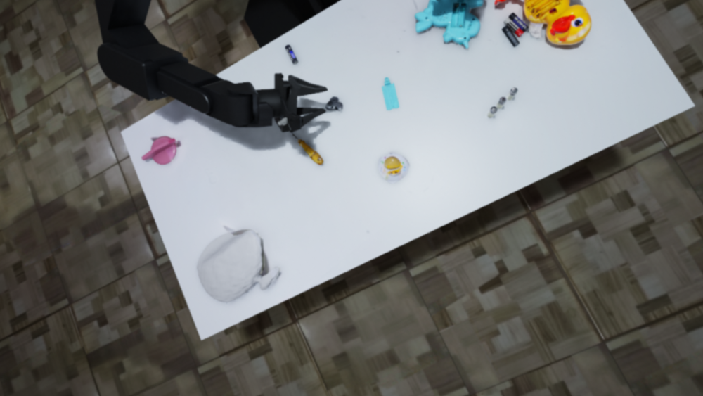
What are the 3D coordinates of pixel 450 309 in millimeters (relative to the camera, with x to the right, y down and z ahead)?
(427, 480, 1767)

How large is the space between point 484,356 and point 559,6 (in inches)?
55.83

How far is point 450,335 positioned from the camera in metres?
1.763

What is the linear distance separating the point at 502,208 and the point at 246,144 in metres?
1.201

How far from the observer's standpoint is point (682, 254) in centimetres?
161.5

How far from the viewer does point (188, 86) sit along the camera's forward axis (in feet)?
2.443

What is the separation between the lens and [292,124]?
705 millimetres

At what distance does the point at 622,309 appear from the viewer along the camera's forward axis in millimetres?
1647

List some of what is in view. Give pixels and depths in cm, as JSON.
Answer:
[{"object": "white bag", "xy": [218, 264], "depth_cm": 94.0}, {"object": "turquoise toy animal", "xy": [457, 13], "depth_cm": 89.3}]

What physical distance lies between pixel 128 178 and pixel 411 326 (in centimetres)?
164.0

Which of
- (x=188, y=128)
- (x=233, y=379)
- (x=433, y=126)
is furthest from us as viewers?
(x=233, y=379)

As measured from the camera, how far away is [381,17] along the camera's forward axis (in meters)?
0.936

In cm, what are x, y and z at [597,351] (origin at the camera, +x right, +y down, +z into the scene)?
(98.4, 61.2, 165.8)

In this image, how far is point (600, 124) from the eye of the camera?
841 millimetres

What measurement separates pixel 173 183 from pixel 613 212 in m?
1.664

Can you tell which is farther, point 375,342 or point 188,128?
point 375,342

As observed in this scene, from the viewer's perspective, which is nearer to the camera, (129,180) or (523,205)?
(523,205)

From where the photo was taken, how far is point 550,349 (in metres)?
1.689
